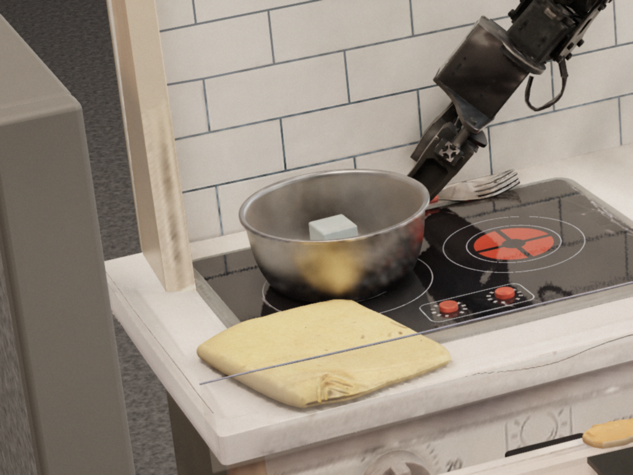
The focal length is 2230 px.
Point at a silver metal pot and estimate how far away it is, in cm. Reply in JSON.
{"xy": [285, 235], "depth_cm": 143.0}
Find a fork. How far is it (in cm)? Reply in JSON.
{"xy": [462, 188], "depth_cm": 150.9}
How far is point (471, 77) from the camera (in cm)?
144.1
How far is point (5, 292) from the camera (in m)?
1.03
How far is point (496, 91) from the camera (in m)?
1.44
